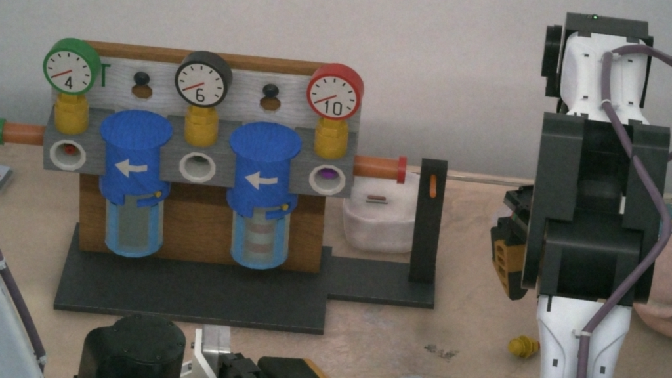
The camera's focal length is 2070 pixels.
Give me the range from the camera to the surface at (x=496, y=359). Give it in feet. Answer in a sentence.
It's roughly 6.2 ft from the lens.
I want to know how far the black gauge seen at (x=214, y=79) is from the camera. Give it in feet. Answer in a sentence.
It's roughly 5.9 ft from the lens.
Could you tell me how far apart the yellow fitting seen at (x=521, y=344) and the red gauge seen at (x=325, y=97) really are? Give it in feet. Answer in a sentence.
The distance is about 1.0 ft.
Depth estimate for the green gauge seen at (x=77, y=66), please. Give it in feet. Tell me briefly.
Maybe 5.9 ft.
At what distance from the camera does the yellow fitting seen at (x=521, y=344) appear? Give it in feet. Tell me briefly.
Somewhere near 6.2 ft.
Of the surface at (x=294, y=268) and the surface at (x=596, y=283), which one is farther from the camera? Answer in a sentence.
The surface at (x=294, y=268) is further.
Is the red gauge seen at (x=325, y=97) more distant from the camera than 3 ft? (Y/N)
Y.
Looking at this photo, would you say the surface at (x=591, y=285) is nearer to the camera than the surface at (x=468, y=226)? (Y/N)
Y.
